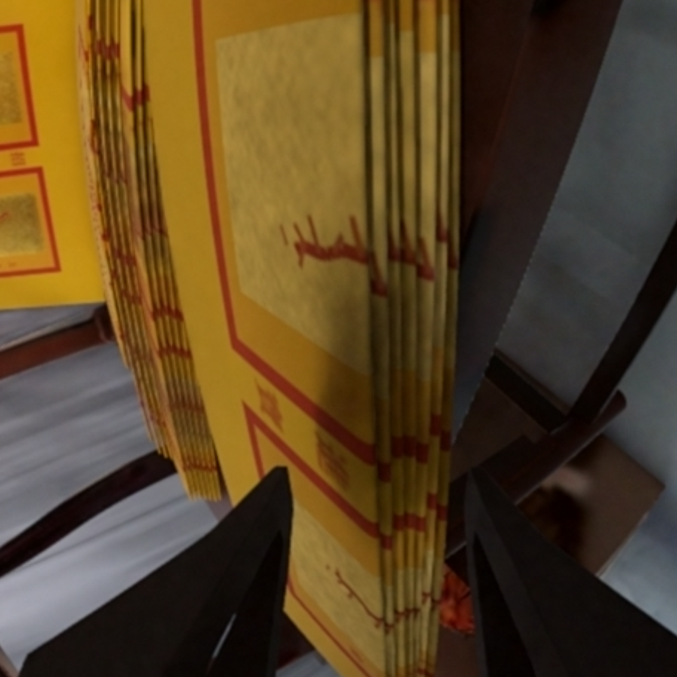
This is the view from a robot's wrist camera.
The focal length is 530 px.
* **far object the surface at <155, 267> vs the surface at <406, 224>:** the surface at <155, 267>
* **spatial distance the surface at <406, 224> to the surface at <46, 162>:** 45cm
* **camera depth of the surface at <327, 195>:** 10cm
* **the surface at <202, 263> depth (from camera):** 17cm
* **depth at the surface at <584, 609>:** 6cm
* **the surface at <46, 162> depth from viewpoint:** 42cm
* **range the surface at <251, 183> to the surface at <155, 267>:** 14cm
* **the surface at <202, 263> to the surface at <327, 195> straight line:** 8cm
